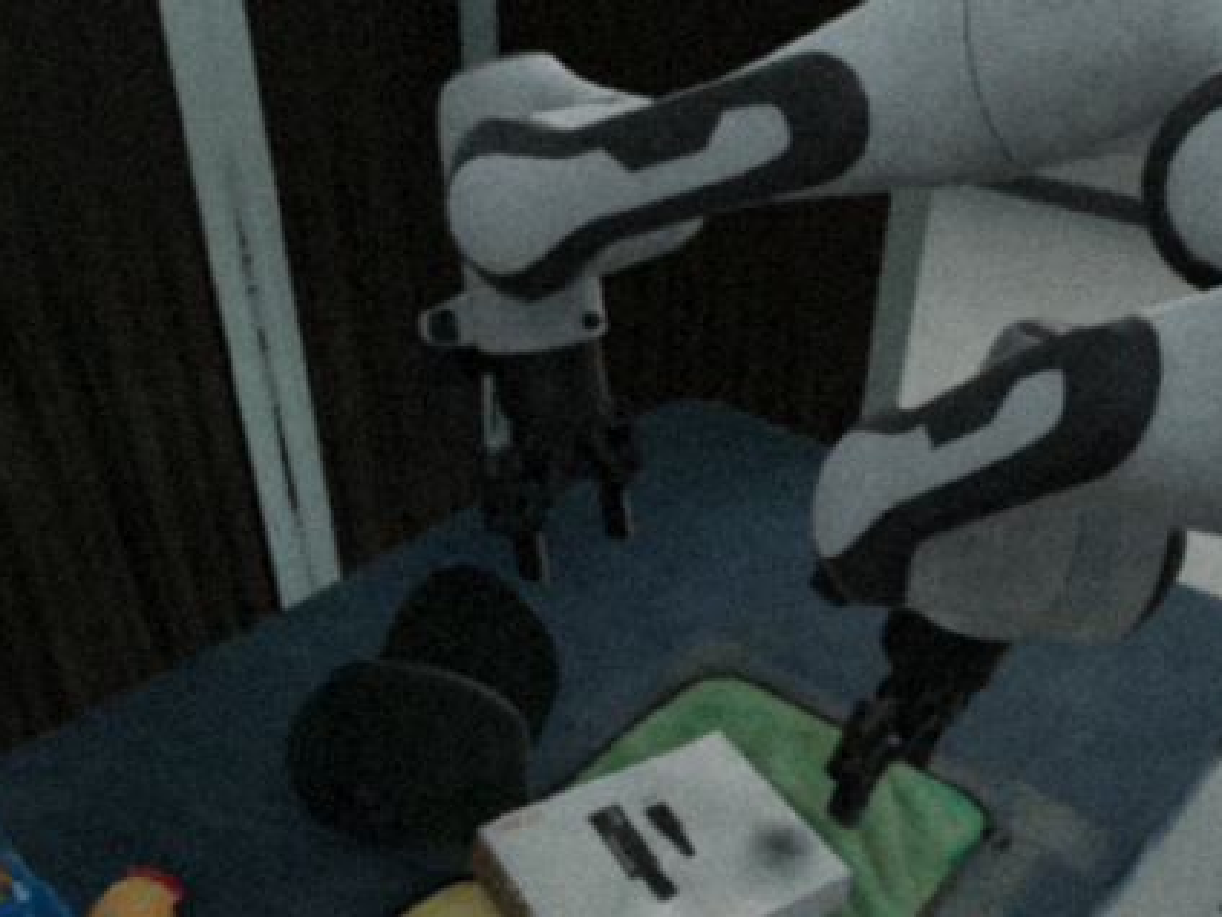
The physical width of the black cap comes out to 0.216 m.
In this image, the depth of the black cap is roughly 0.926 m.
